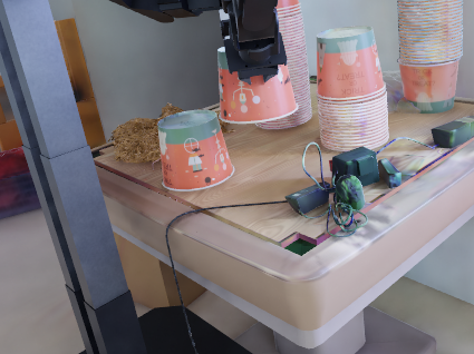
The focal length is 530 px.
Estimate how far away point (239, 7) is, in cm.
73.9
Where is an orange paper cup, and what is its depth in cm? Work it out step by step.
Pixel: (210, 164)
Endpoints: (160, 153), (226, 148)
Size in pixels = sqrt((226 - 160)**2 + (153 - 148)**2) = 66 px
Physical size ~ 14.0 cm
Depth = focal length * physical size / size in pixels = 530 * 14.0 / 66 = 112.4 cm
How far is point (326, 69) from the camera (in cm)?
118.6
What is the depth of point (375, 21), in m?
1.72
